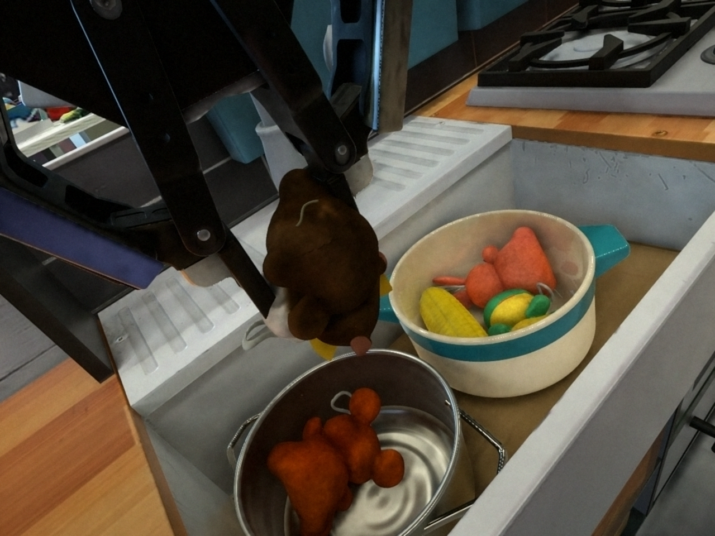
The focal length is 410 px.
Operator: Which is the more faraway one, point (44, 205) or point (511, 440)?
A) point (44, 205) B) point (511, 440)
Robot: B
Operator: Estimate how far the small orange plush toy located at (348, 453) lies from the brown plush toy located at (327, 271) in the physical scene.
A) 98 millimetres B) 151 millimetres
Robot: B
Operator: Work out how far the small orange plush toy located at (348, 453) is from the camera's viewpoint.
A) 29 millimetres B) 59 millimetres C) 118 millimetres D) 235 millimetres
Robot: D
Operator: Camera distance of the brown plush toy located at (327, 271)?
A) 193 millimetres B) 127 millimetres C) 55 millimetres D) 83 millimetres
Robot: B
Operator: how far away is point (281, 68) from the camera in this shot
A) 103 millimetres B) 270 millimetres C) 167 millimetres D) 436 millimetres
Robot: A
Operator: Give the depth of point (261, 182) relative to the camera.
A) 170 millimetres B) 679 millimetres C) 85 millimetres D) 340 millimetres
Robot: D
